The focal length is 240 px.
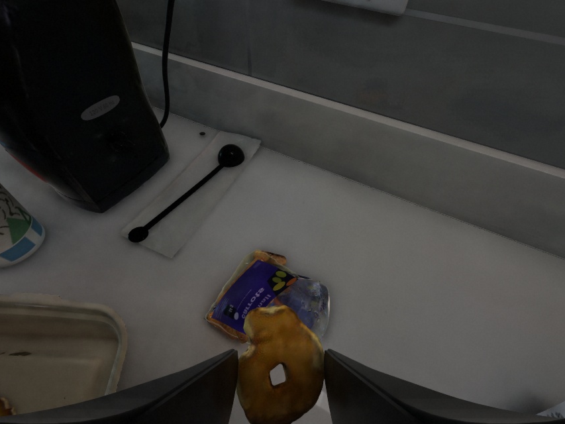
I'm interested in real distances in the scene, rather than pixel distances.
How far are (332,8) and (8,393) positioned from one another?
447 mm

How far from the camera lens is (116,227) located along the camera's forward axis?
0.309m

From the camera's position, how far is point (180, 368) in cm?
22.2

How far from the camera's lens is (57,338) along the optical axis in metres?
0.210

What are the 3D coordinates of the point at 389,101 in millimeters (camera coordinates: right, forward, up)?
(129, 291, 133)

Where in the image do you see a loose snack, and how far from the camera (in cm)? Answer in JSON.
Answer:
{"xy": [285, 402], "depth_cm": 9.3}

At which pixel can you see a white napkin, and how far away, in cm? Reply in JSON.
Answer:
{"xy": [167, 234], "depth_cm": 30.4}

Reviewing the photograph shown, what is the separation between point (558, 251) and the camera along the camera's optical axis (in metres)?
0.309

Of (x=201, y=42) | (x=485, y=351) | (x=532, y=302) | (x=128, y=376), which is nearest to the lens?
(x=128, y=376)

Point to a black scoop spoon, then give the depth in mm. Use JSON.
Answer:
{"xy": [233, 155], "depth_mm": 373}

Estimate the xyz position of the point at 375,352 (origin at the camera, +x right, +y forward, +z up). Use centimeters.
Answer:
(9.1, 23.7, -13.7)

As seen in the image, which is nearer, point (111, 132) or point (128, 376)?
point (128, 376)

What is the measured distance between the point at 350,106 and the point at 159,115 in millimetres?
357

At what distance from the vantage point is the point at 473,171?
28.8 centimetres

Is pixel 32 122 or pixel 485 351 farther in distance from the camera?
pixel 485 351

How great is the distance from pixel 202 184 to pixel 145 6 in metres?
0.270

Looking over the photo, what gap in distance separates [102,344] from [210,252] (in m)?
0.126

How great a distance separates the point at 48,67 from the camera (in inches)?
8.12

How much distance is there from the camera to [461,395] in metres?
0.219

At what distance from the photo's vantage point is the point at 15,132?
0.223m
